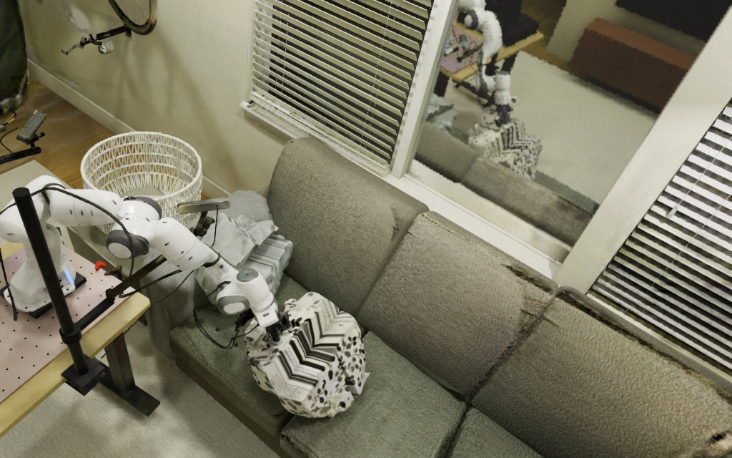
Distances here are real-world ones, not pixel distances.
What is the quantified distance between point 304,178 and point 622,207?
1286 millimetres

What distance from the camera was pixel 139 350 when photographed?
102.40 inches

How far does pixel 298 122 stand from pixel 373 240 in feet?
2.54

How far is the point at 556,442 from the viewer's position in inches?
82.07

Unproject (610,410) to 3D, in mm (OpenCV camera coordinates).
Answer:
(897, 664, 1976)

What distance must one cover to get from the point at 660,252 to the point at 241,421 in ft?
6.01

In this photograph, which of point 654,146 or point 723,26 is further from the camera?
point 654,146

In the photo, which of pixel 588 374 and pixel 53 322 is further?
pixel 588 374

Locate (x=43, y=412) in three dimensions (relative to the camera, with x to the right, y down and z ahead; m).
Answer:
(-1.385, 0.787, 2.316)

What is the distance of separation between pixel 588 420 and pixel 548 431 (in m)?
0.16

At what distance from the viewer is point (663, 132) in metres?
1.71

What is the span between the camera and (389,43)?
2145 millimetres

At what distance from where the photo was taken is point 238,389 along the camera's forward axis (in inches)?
81.69

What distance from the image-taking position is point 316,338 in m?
2.08

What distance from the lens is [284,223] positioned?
2.46m

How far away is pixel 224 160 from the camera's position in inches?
124.10

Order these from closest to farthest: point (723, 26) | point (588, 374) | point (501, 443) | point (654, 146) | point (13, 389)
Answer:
point (723, 26), point (13, 389), point (654, 146), point (588, 374), point (501, 443)
